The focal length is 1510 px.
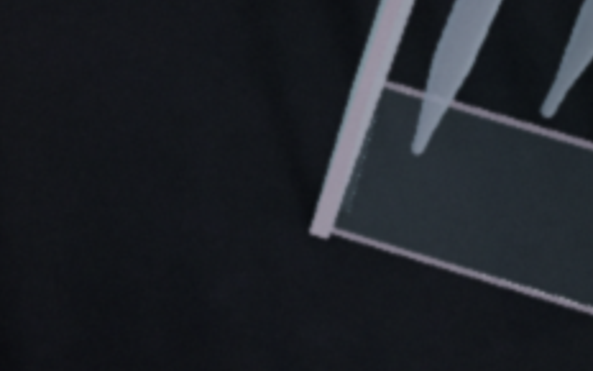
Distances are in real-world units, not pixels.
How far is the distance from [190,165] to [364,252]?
0.166ft

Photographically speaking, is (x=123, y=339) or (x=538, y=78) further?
(x=538, y=78)

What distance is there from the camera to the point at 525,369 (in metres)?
0.385

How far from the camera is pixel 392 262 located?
0.392m

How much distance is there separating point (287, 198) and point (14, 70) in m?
0.081

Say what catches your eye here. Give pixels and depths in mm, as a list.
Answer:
- clear tall rack (499, 228): 387 mm

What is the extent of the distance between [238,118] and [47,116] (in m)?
0.051

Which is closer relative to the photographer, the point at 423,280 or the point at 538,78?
the point at 423,280

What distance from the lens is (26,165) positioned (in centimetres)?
39.0

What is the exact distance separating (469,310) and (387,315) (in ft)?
0.070

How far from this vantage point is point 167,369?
0.373 m

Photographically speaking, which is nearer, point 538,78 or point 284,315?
point 284,315

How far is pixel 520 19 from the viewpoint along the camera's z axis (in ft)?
1.404

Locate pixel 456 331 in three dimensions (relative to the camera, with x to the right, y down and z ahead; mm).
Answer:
(40, 37, 387)

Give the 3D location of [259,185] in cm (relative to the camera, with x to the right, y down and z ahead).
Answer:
(-1.0, 0.0, 39.6)

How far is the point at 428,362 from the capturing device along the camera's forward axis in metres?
0.382

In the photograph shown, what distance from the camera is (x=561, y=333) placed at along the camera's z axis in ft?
1.279

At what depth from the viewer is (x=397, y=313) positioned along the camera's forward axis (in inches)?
15.22
